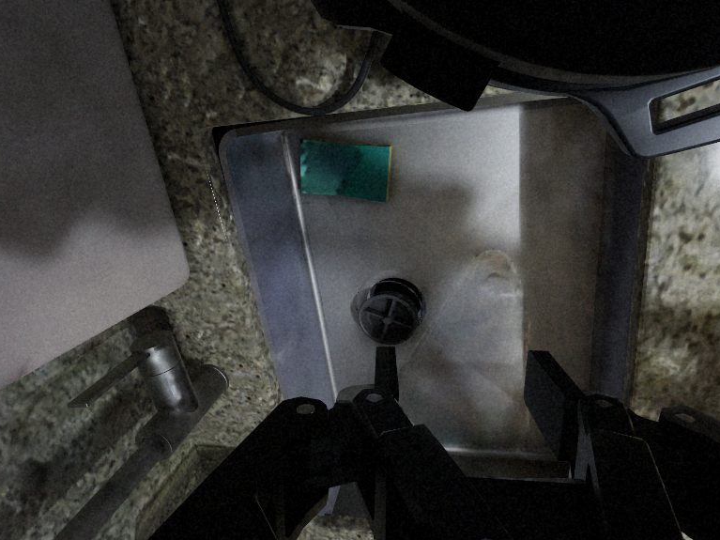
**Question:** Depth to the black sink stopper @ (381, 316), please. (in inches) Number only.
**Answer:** 23.5

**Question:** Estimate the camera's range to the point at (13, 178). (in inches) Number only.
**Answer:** 12.5

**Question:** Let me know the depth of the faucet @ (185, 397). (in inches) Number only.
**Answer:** 18.0

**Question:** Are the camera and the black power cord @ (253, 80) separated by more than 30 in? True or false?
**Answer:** false

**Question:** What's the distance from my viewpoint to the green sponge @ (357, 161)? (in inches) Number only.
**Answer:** 20.5

